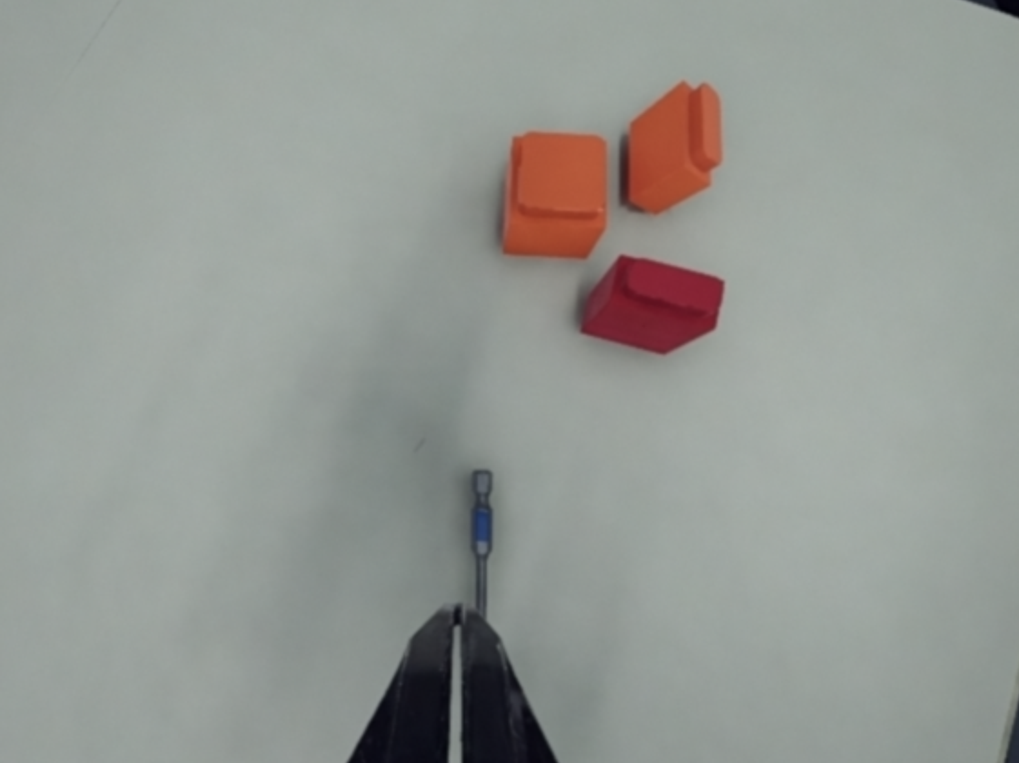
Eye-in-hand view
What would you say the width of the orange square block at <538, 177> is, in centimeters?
3.2
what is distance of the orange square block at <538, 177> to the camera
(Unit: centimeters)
12.0
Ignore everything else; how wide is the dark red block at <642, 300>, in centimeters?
4.0
